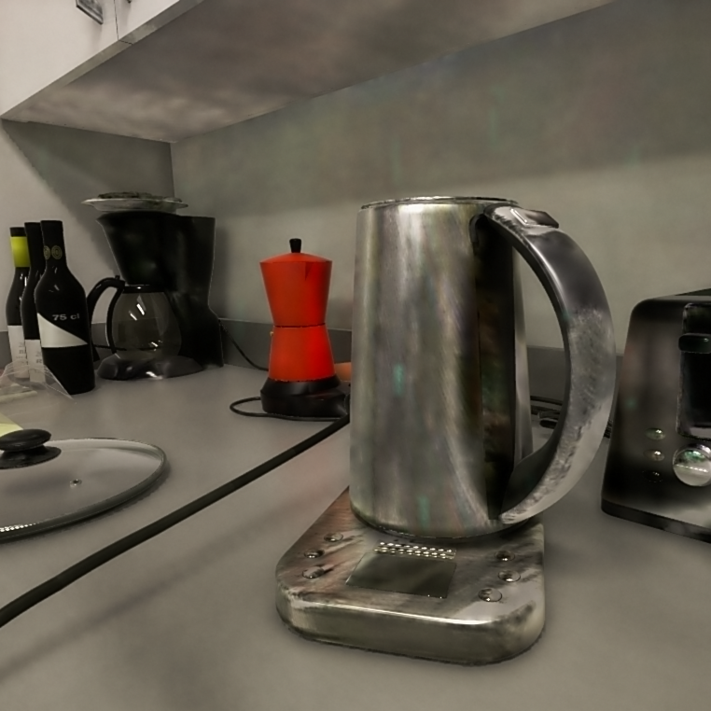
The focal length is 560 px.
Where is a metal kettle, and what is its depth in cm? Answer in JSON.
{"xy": [430, 382], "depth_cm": 36.1}
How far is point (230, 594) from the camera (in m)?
0.363
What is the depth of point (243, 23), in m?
0.659
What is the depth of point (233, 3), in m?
0.607
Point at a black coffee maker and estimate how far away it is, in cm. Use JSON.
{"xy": [160, 258], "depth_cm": 110.0}
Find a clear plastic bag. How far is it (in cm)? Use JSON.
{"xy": [0, 404], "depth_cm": 77.5}
